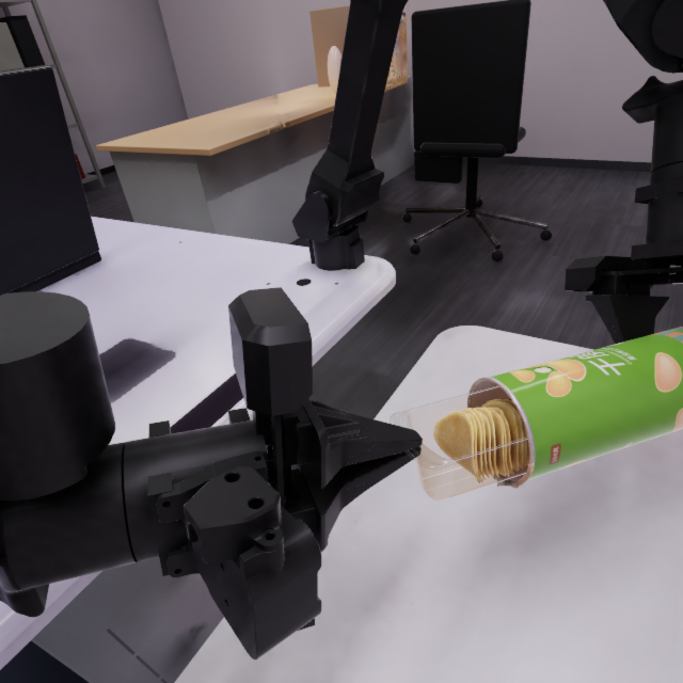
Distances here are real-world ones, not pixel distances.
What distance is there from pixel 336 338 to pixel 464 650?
312 mm

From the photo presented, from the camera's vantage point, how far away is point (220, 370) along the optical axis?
1.547 ft

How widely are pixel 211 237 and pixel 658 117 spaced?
2.044 ft

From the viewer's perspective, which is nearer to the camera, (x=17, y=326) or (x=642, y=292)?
(x=17, y=326)

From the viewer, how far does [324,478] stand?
0.767 feet

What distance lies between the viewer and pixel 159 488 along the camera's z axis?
0.21 meters

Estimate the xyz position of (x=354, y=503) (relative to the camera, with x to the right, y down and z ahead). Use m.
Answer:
(0.012, 0.144, 0.432)

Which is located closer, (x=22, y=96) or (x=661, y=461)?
(x=661, y=461)

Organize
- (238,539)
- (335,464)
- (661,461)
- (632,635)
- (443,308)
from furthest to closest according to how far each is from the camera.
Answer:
(443,308)
(661,461)
(632,635)
(335,464)
(238,539)

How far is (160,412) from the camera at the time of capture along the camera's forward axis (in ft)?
1.41

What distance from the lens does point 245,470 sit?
19.4cm

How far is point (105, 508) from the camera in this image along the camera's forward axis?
0.681 feet

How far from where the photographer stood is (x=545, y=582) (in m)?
0.36

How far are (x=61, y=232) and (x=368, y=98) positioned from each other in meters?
0.46

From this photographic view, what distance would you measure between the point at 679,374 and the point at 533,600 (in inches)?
7.34

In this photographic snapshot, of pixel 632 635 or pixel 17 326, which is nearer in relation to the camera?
pixel 17 326

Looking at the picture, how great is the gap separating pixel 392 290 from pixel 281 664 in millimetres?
1879

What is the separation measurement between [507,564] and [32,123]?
0.69 m

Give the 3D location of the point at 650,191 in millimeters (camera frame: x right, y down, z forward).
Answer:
(217, -105, 340)

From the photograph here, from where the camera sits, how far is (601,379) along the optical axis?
0.967ft

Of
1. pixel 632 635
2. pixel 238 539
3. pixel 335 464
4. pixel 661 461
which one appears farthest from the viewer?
pixel 661 461

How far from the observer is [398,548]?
0.39 m

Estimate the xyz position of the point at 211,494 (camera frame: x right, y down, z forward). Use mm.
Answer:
(-48, 57, 181)
